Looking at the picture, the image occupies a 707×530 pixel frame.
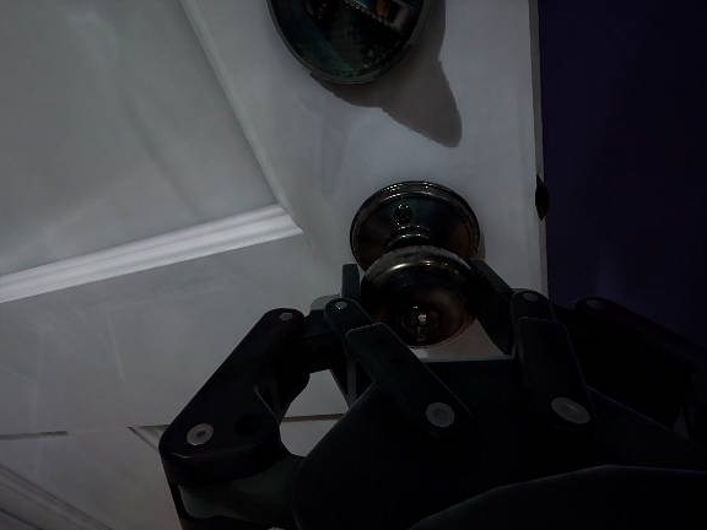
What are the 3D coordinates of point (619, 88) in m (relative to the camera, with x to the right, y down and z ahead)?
(0.211, -0.140, 0.285)

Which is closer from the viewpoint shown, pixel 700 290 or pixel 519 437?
pixel 519 437

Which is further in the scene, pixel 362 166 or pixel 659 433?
pixel 362 166

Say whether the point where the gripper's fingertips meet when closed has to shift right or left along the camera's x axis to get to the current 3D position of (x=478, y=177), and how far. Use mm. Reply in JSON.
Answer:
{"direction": "right", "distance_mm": 32}

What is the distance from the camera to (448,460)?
68 mm

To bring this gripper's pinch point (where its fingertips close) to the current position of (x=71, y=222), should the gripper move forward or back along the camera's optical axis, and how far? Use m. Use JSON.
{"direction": "forward", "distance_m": 0.069}

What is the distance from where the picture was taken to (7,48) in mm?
177

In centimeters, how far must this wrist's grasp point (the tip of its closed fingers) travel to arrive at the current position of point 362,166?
5.9

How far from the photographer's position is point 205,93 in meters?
0.178

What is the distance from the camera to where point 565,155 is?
0.313 metres

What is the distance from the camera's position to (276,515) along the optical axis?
0.070 meters

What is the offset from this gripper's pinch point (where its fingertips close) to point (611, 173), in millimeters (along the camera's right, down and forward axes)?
(206, -89, 153)

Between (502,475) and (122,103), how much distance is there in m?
0.228

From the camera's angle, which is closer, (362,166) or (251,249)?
(362,166)

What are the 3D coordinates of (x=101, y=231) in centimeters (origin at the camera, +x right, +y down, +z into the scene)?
(-17.1, -2.3, 24.1)

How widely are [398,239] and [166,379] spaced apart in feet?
0.841

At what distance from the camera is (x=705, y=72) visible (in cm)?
28.1

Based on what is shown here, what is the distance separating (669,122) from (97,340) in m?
0.506

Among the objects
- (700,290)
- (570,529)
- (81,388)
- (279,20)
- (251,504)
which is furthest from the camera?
(700,290)

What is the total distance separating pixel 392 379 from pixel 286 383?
0.052m

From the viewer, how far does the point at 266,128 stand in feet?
0.550

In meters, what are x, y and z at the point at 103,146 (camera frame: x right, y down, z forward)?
(-0.143, -0.068, 0.203)

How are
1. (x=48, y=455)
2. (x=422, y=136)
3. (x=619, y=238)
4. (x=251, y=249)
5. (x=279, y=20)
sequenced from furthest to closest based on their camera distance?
(x=48, y=455), (x=619, y=238), (x=251, y=249), (x=422, y=136), (x=279, y=20)

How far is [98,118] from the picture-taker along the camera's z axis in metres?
0.193

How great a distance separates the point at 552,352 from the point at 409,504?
5.1cm

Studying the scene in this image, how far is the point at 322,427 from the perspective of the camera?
0.357 meters

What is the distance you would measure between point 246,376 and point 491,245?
147mm
